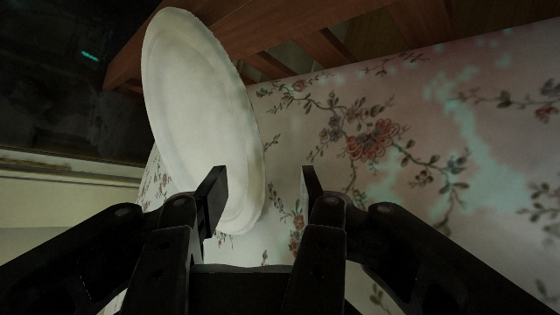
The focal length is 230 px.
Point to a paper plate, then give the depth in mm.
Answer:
(216,114), 228 mm

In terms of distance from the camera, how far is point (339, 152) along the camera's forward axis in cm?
20.3

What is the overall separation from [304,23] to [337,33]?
110.5cm

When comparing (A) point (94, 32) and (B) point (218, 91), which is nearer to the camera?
(B) point (218, 91)

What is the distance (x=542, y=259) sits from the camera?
0.108 m

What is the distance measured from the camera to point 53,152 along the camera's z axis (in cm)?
60.1

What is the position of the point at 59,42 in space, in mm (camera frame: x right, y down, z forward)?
(-549, -287, 570)

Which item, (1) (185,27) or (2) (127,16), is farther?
(2) (127,16)

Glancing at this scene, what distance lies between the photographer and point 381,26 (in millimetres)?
1073

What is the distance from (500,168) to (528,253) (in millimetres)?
45

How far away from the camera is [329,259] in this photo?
5.4cm

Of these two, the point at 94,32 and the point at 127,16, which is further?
the point at 127,16

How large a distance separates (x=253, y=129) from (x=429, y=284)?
0.140m

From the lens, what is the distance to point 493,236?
0.122m

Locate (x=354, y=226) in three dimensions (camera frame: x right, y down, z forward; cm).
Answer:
(2.7, 2.5, 8.2)

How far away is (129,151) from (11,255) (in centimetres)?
34.9

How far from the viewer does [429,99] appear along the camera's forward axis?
0.169m

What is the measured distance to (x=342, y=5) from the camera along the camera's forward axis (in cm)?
18.5
